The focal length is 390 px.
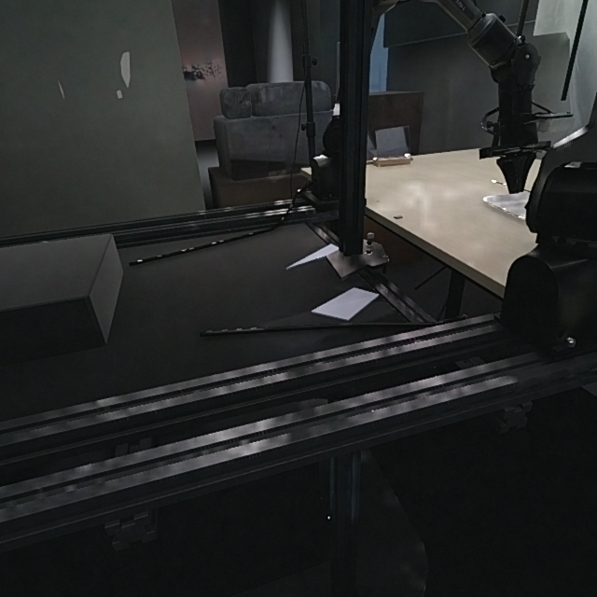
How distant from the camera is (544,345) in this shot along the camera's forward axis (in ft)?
1.192

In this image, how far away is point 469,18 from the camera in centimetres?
69.2

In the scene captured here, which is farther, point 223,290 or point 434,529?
point 434,529

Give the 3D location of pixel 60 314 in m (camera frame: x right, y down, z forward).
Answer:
(-0.266, 0.018, 0.436)

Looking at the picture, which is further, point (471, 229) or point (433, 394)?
point (471, 229)

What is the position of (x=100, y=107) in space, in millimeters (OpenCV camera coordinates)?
(-869, -837, 1716)

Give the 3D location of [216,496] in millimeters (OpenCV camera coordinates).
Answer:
(-112, 272, 536)

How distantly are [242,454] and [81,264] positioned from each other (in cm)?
37.3

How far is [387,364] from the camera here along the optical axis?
15.63 inches

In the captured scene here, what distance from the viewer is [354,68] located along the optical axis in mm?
492

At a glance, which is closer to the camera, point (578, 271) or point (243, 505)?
point (578, 271)

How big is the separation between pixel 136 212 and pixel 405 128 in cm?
144.4

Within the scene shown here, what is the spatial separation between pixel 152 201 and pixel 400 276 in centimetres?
138.4

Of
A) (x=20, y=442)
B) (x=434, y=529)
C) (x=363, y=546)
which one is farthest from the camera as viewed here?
(x=434, y=529)

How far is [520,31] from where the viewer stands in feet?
4.206

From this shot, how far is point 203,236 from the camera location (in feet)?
2.636

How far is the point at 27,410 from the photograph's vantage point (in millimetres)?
380

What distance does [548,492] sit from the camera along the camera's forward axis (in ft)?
3.472

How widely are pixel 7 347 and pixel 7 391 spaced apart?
55 millimetres

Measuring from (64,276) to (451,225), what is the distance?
644mm

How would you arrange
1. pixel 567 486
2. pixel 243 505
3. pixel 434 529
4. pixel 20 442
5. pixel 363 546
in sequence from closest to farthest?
pixel 20 442, pixel 243 505, pixel 363 546, pixel 434 529, pixel 567 486

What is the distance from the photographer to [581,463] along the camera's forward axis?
3.708 feet

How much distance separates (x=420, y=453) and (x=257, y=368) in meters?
0.989
